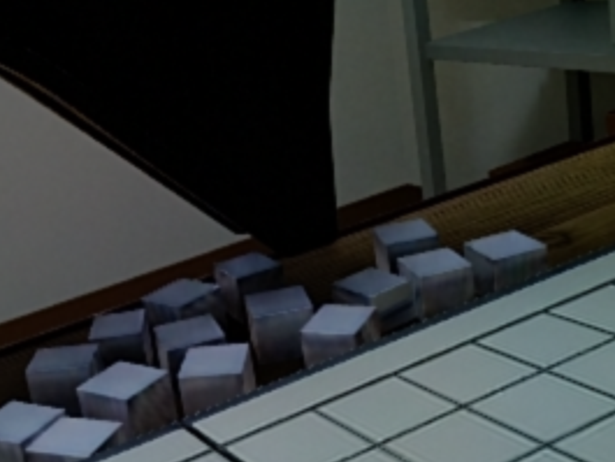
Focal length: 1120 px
How far would I have to move to get from pixel (511, 328) to the white block at pixel (8, 456) in a straight line?
=> 7.8 centimeters
whats closer to the camera pixel (15, 98) or pixel (330, 330)
=> pixel (330, 330)
What's the range from the camera to pixel (583, 384)?
=> 15.0 centimeters
Which one is farther, camera-wise: pixel (360, 282) or the white block at pixel (8, 456)?
=> pixel (360, 282)
What distance is pixel (19, 114) from the camera at?
=> 209.8 centimeters
Pixel (19, 114) and pixel (89, 358): distance?
=> 198.8 centimeters
Find the real distance, not the image one, between pixel (583, 384) and pixel (15, 98).
=> 204.2 centimeters
Please tell me the depth of pixel (511, 328) as seen from the camera.
=> 16.9 centimeters
